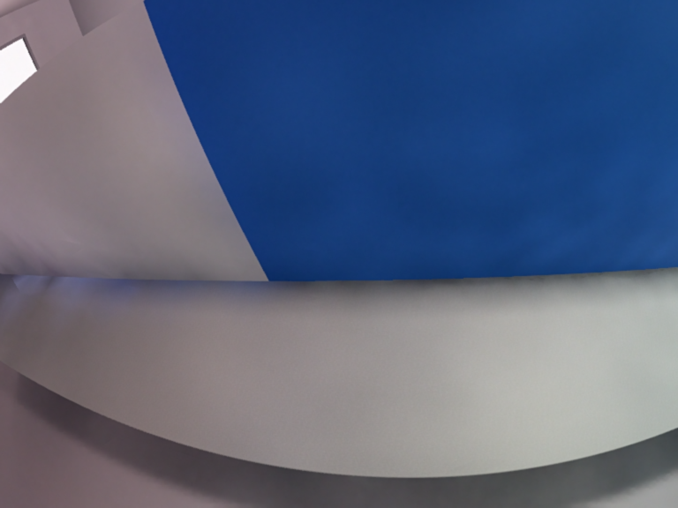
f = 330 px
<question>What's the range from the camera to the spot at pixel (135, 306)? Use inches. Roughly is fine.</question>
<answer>37 in.</answer>
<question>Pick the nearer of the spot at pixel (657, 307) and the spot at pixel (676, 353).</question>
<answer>The spot at pixel (676, 353).</answer>
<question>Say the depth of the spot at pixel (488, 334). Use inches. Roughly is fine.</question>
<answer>28 in.</answer>
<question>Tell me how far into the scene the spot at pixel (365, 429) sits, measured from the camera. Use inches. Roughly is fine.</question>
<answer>24 in.</answer>
